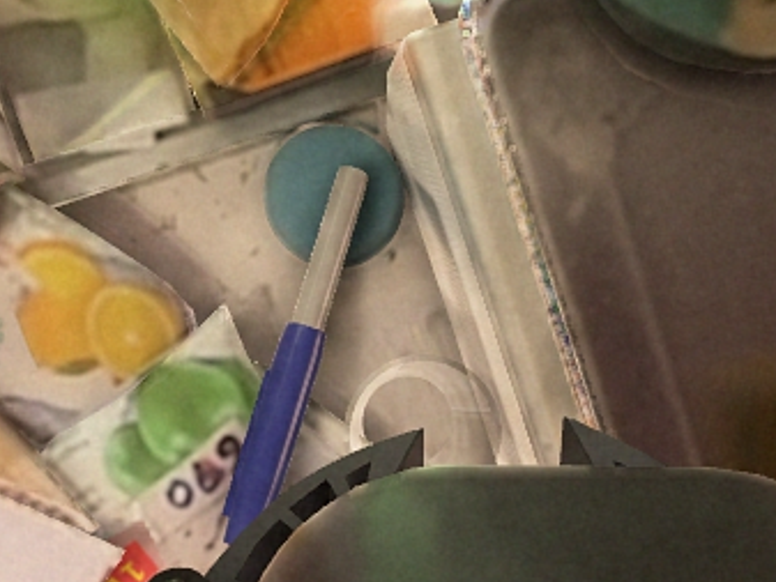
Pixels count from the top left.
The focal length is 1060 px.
What's the along-axis gap between the gripper tips and the fruit drink packet at (x=40, y=288)? Answer in centimetres. Digits only.
=> 12.8
Check whether the marker at (x=341, y=217) sits less than 33 cm away from the jaw tips.
=> yes
Is pixel (x=484, y=348) still farther away than 28 cm along the line the tool tip is pointing?
=> no
Does the extended centerline of the gripper come within 2 cm of pixel (x=484, y=348)?
=> no
Would you say the fruit drink packet at (x=40, y=288) is left or right of the gripper?
=> left
